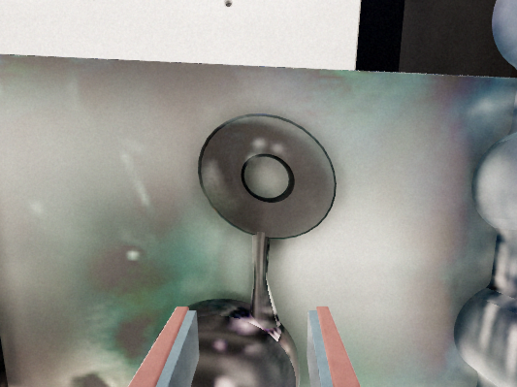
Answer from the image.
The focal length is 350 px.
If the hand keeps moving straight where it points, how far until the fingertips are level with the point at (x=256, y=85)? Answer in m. About 0.065m.
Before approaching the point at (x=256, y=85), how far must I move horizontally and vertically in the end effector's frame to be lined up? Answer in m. It's 0.001m to the left and 0.088m up in the gripper's frame.
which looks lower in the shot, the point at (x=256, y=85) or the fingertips The fingertips are lower in the shot.
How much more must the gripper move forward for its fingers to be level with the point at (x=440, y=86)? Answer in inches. Around 2.5in forward.
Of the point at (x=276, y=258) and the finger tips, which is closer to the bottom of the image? The finger tips are closer to the bottom edge than the point at (x=276, y=258).
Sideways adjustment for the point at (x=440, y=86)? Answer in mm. Close to 87mm to the right.
